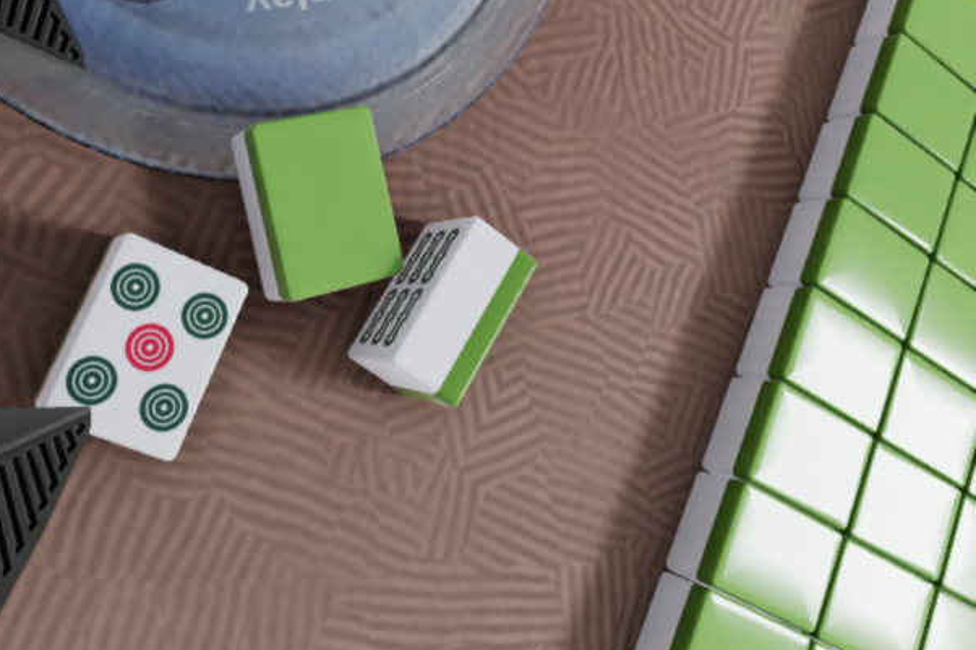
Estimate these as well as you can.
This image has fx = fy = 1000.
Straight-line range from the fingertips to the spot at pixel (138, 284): 5.7 cm.
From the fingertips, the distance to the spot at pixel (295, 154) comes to 8.9 cm.
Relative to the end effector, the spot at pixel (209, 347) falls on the right.
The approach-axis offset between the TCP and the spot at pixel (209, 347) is 6.3 cm.
